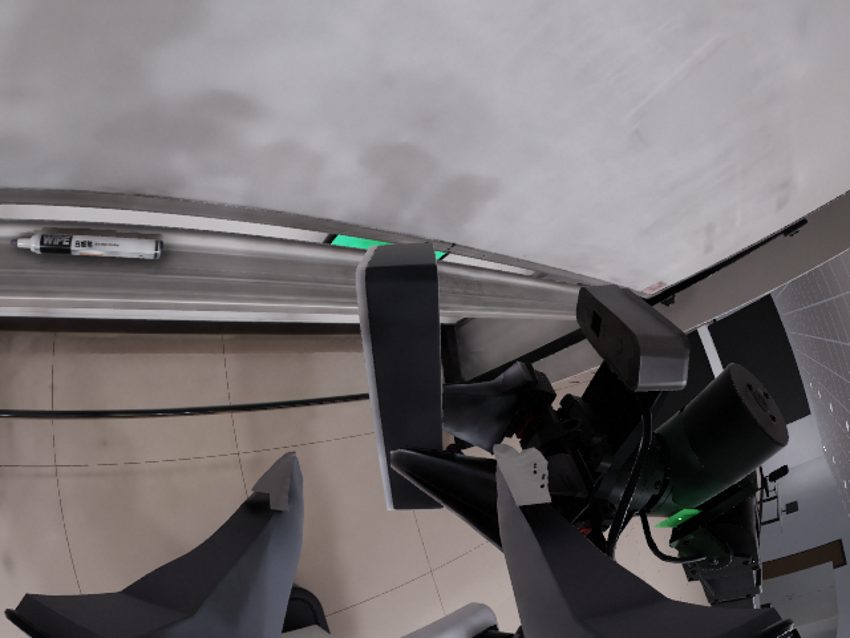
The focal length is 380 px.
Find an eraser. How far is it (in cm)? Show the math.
Location: (412, 367)
Edge pixels: (366, 379), (440, 375)
Size in pixels = sqrt((440 - 366)^2 + (379 - 375)^2) = 74 px
Physical size ≈ 2.8 cm
Distance = focal length * physical size / size in pixels = 380 * 2.8 / 74 = 14.4 cm
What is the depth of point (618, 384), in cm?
17.9
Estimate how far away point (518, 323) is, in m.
1.57
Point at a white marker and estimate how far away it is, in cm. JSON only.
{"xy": [68, 245], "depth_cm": 19.2}
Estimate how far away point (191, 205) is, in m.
0.25
